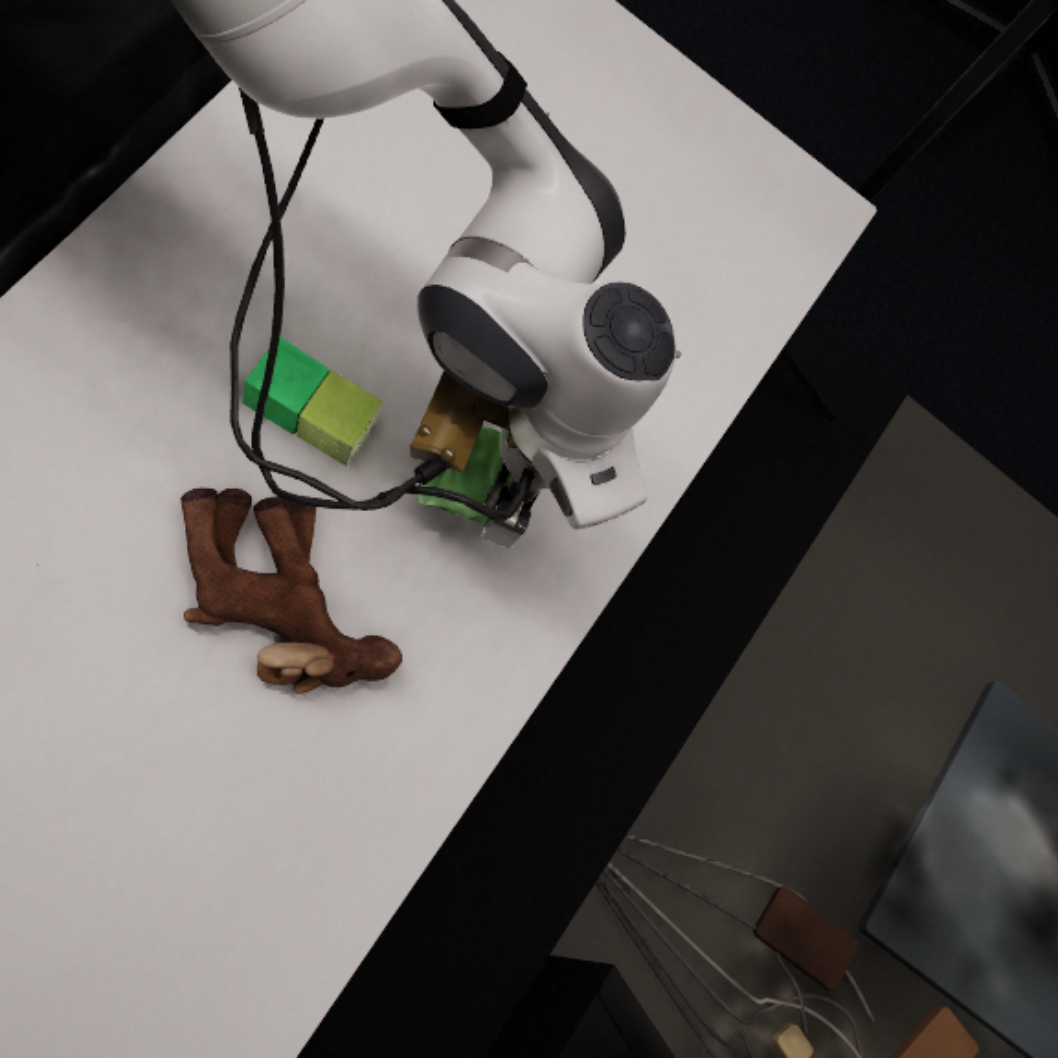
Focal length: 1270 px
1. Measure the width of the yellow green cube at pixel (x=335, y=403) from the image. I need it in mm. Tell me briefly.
Just about 62 millimeters.
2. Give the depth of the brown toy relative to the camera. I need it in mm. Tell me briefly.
Somewhere near 1089 millimeters.
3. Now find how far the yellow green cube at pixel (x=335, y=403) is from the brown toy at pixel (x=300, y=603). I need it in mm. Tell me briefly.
It comes to 187 millimeters.
